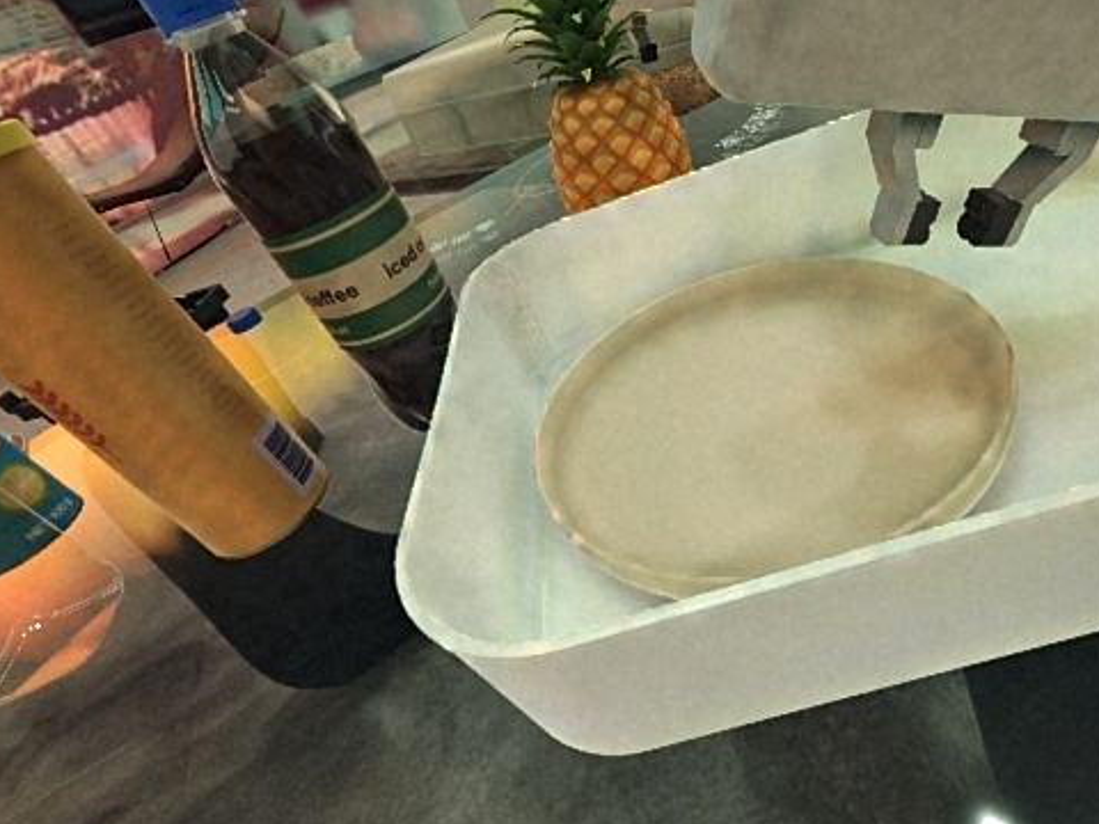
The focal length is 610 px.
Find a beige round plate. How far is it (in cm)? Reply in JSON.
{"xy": [722, 431], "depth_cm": 26.6}
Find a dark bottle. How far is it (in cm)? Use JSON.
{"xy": [340, 216], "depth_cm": 26.3}
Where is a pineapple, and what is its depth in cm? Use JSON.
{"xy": [637, 127], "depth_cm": 36.1}
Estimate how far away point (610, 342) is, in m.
0.322
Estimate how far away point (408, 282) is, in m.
0.291
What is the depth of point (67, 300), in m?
0.236
